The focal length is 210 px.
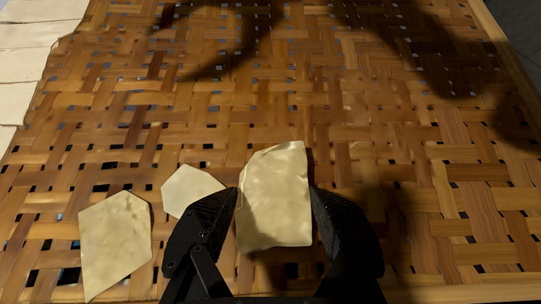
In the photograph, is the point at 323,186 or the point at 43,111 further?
the point at 43,111

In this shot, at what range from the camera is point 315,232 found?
211 mm

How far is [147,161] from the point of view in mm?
243

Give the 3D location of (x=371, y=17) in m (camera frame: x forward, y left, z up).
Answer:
(0.328, -0.161, 0.214)

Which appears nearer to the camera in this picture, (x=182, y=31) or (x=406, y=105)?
(x=406, y=105)

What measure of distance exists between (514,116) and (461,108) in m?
0.063

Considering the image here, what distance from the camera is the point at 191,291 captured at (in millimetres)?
101

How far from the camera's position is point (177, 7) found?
34.1cm

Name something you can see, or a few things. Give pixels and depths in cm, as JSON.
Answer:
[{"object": "woven bamboo tray", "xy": [351, 130], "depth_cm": 25.3}, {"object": "flat dough sheet", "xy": [272, 180], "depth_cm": 19.9}]

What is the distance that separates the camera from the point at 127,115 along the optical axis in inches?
10.52

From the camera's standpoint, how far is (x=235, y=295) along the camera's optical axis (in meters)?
0.191

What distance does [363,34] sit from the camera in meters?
0.314

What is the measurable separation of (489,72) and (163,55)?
0.463 meters

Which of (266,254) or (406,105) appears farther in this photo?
(406,105)

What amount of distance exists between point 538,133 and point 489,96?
0.066 metres

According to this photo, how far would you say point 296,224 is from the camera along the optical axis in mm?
187

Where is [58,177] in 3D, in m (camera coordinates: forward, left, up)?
(0.237, 0.238, -0.028)

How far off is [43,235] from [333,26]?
501 millimetres
